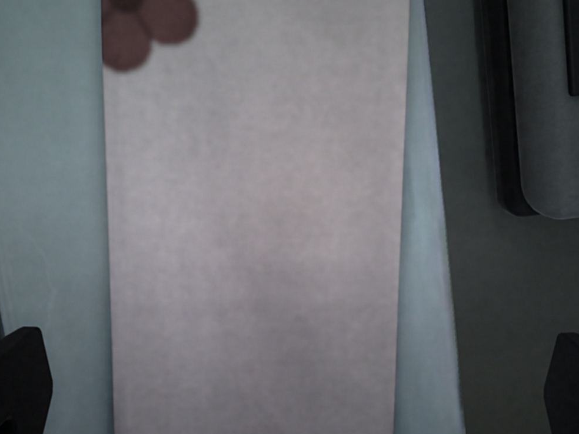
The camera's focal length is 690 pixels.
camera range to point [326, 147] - 15 centimetres
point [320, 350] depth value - 16 centimetres
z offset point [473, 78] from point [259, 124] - 77 centimetres
